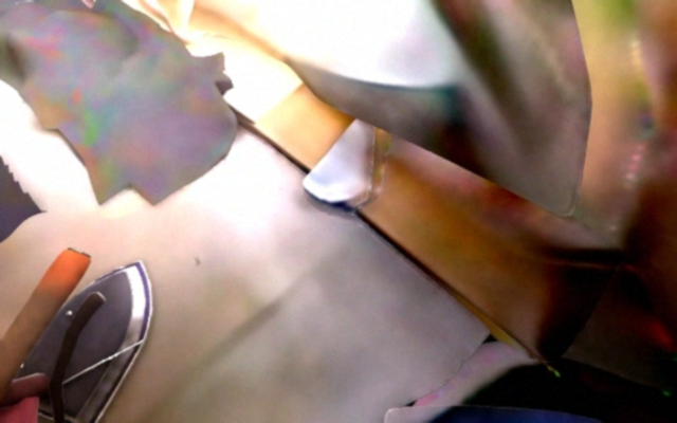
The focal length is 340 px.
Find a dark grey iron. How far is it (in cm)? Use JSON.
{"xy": [108, 329], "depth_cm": 46.7}
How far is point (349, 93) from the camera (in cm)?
59.0
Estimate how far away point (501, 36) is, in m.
0.39
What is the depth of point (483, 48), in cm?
41.1
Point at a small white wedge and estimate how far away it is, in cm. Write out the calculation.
Position in the image: (353, 168)
Edges: (321, 207), (373, 146)
Size in pixels = sqrt((373 - 321)^2 + (207 - 146)^2) = 80 px
Real size: about 14.3 cm
Depth = focal length * real size / size in pixels = 340 * 14.3 / 80 = 60.8 cm
